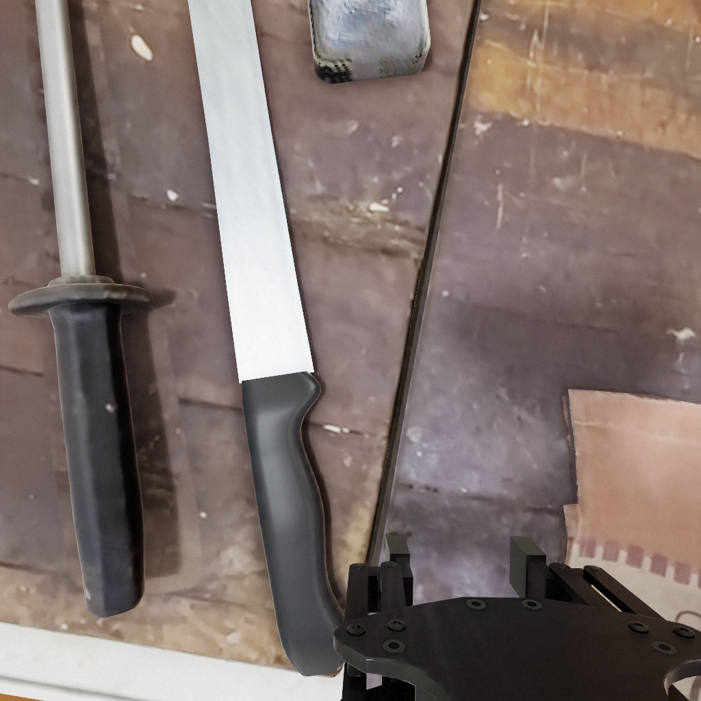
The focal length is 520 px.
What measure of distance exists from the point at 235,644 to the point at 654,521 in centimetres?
20.0

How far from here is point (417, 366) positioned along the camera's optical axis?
24.3cm

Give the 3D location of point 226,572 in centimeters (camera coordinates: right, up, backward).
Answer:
(-5.6, -10.0, -23.7)

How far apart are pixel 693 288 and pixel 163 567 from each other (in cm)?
27.7

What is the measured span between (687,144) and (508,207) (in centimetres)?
9.1

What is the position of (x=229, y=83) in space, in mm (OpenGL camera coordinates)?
(-54, 119, -234)

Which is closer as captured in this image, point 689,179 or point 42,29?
point 42,29

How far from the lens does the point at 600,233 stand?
0.806 feet

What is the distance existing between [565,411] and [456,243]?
0.306 feet

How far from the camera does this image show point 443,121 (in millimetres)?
241

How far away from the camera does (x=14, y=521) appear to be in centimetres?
23.4

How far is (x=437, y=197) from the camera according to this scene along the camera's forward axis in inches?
10.54

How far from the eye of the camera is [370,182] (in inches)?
9.49

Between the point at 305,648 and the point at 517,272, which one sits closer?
the point at 305,648

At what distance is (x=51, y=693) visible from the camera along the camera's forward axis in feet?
0.877

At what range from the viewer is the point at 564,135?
0.804 ft

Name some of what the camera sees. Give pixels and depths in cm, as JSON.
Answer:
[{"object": "silver bladed knife", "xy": [264, 365], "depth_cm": 23.1}, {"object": "honing steel", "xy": [98, 504], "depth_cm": 19.7}]
